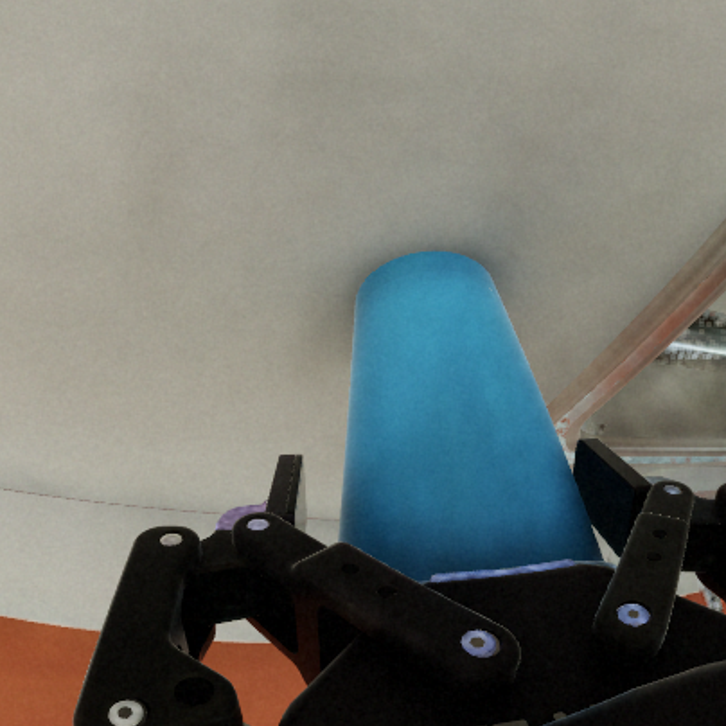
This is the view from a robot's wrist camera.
Which one's further back, the spot at pixel (288, 685) or the spot at pixel (424, 374)?
The spot at pixel (288, 685), it's more distant.

Report the depth value at the spot at pixel (54, 617).
Its depth is about 12.8 in.

Depth to the spot at pixel (284, 110), please.
Close to 5.4 in.

Tell me the depth offset from the spot at pixel (468, 277) to the spot at pixel (559, 371).
Close to 3.2 in.

Distance between the spot at pixel (468, 277) and the spot at pixel (54, 617) please
Straight line: 14.8 in.

Estimate the camera's range to the spot at pixel (491, 29).
4.7 in.

Roughly how far is the spot at pixel (491, 29) from the spot at pixel (424, 374) in the actual scene?
3.9 in

